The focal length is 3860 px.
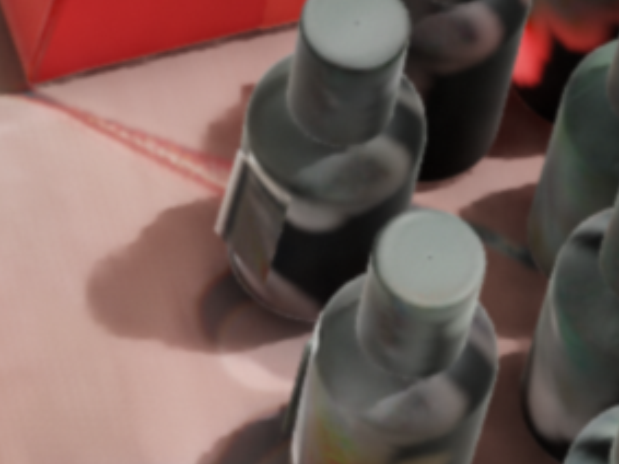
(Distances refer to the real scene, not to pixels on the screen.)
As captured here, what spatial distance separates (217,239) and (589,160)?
0.283ft

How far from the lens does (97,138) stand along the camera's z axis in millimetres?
803

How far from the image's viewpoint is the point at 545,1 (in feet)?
2.564

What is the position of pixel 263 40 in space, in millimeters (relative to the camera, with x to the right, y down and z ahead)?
(-10, -41, 818)

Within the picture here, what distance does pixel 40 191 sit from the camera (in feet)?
2.609

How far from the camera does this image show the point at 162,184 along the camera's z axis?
0.799m

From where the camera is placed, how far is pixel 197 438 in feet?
2.527

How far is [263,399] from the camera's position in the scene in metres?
0.776

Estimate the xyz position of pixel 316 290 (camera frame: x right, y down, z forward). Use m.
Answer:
(0.001, 0.012, 0.772)

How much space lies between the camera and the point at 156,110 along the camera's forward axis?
0.807m

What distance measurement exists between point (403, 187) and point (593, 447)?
2.72 inches

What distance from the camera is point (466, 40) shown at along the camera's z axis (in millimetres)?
758

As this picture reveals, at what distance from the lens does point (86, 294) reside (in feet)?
2.573

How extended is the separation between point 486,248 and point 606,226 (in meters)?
0.065

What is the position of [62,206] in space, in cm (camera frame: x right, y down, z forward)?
(-5.1, -0.5, 79.4)

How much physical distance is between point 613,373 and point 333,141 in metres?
0.069
